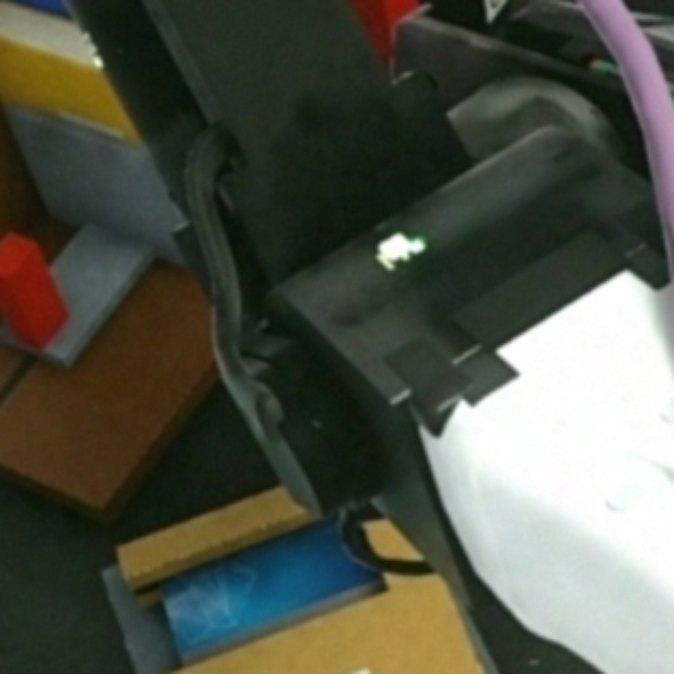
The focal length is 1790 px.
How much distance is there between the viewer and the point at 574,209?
32.8 centimetres

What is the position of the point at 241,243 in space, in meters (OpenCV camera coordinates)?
(-0.021, -0.021, 0.397)

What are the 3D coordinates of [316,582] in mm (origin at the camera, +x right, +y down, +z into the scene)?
(-8, 94, 685)

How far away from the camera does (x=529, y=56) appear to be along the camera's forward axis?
0.465 metres

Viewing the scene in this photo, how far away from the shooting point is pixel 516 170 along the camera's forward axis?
0.342 m

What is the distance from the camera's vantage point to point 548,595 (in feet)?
0.997

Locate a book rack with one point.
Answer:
[112, 363]

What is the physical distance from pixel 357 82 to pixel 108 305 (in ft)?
1.578

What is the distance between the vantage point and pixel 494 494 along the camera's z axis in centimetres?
29.6

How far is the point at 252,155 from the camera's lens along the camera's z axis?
371 millimetres

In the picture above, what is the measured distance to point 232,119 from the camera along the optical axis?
1.214 feet

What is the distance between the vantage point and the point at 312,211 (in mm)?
375
